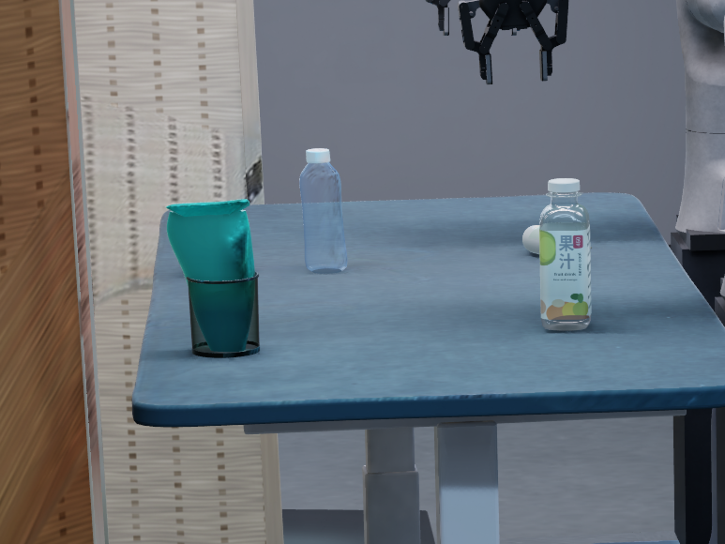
Identify whichever of the green packet @ (206,233) and point (160,232) lies farther from the camera. Answer: Point (160,232).
Could you figure out which of point (98,283) and point (333,311) is farther away? Answer: Point (98,283).
Please determine whether point (114,306) is closer to the camera than the tall clear water bottle @ (325,196). Answer: No.
Is point (130,45) located more distant from the camera compared to point (20,181)? Answer: Yes.
